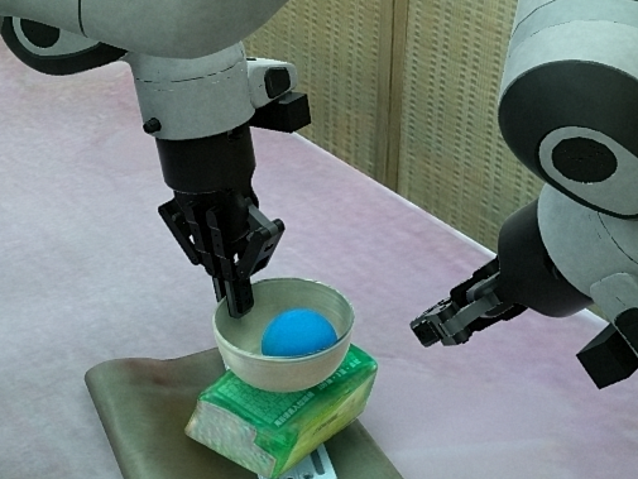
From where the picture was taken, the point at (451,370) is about 111cm away.
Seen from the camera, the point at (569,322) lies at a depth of 117cm.
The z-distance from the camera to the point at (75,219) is 136cm.
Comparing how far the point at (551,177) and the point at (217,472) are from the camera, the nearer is the point at (551,177).
